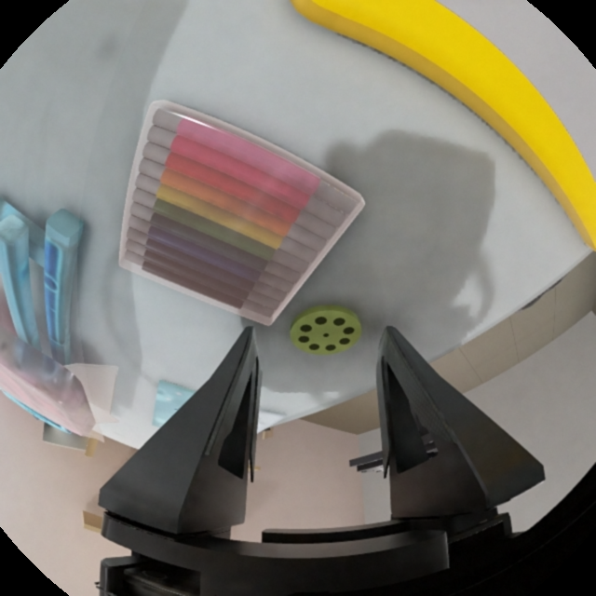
The distance of the surface at (449, 399) from the green stencil disc at pixel (337, 333) is about 5.6 cm.
The distance of the surface at (417, 358) from the surface at (404, 453) is about 4.0 cm.
The distance of the surface at (368, 568) from the surface at (248, 386) is about 7.8 cm.
The distance of the surface at (166, 509) from the surface at (339, 307) is about 8.7 cm.
The scene depth at the surface at (404, 453) is 8.2 cm.
In camera coordinates, the green stencil disc at pixel (337, 333) has a depth of 10.8 cm.
Comparing the surface at (417, 358) and the surface at (166, 509), the more distant object is the surface at (417, 358).
